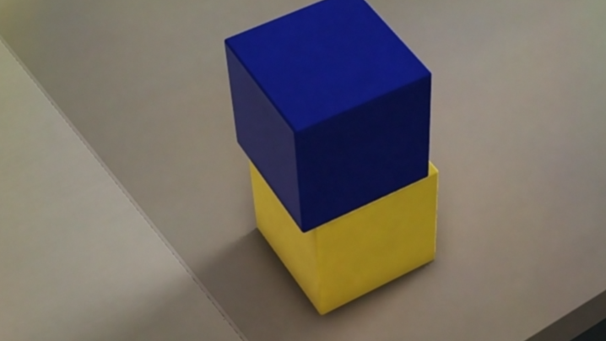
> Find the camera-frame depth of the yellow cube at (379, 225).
0.544 m.
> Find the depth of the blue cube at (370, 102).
0.487 m.
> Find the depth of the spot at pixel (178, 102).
0.661 m.
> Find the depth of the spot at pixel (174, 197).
0.618 m.
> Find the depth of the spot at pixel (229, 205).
0.613 m.
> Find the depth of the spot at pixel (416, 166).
0.529 m.
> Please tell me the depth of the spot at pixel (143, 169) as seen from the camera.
0.631 m.
